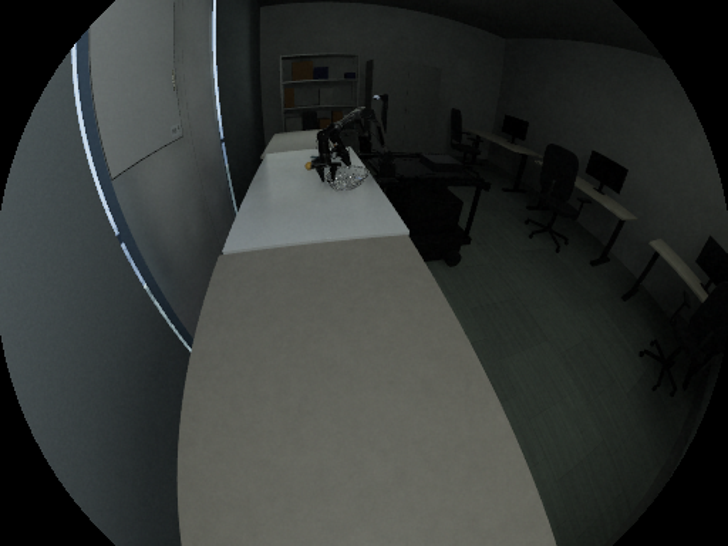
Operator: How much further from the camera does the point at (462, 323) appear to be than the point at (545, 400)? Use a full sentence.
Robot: With the point at (545, 400) set to zero depth, the point at (462, 323) sits at 18.2 in.
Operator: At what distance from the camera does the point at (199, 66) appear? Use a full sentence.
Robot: Measured from the camera, the point at (199, 66) is 43.8 in away.
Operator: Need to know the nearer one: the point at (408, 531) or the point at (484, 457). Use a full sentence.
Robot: Weighing the point at (408, 531) against the point at (484, 457) for camera distance, the nearer is the point at (408, 531).
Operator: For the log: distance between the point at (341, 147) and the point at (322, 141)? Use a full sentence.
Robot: A straight line from the point at (341, 147) to the point at (322, 141) would be 9.9 in long.
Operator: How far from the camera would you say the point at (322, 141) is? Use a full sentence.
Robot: The distance between the camera and the point at (322, 141) comes out to 44.7 in.
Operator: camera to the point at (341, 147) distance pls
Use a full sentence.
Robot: From where the picture was taken, the point at (341, 147) is about 53.4 in away.
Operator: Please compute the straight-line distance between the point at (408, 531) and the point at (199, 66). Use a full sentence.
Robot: The distance separating the point at (408, 531) and the point at (199, 66) is roughly 97.1 in.
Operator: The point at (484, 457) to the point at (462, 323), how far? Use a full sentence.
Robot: The straight-line distance between the point at (484, 457) and the point at (462, 323) is 49.6 in.
